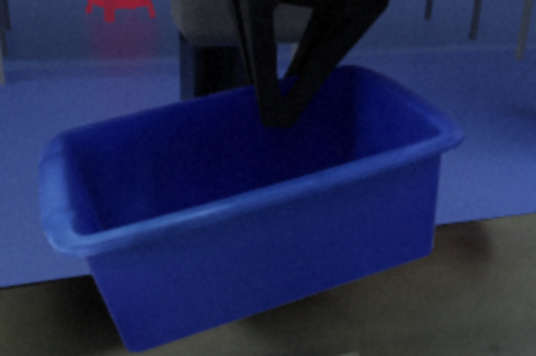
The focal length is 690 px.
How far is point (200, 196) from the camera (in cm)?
33.1
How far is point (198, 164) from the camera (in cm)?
32.4
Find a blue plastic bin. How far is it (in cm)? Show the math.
Position in the image: (207, 226)
Endpoints: (60, 255), (456, 123)
Apparent span = √((456 − 60)² + (255 − 123)²) = 417 px
Actual span ≈ 14.9 cm
Depth = focal length × actual span / apparent span = 690 × 14.9 / 417 = 24.7 cm
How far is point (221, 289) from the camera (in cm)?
25.2
